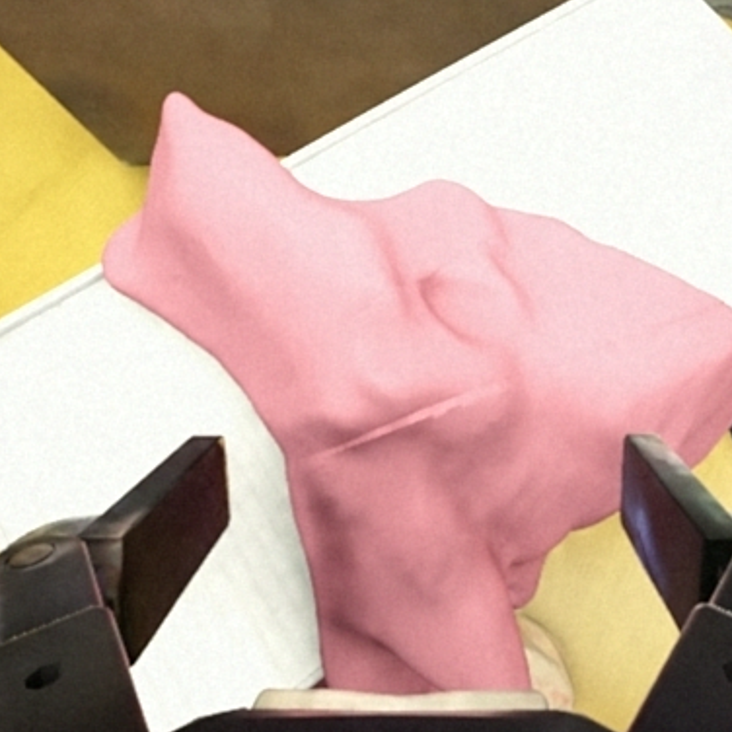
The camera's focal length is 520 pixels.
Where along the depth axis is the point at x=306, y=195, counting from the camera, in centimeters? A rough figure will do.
15
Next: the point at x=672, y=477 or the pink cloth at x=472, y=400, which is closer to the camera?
point at x=672, y=477
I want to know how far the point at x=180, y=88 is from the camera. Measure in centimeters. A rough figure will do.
44
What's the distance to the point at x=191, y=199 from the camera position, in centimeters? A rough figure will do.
16
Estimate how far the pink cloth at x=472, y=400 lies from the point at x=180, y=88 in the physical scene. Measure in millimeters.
431
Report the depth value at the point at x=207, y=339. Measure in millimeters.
185
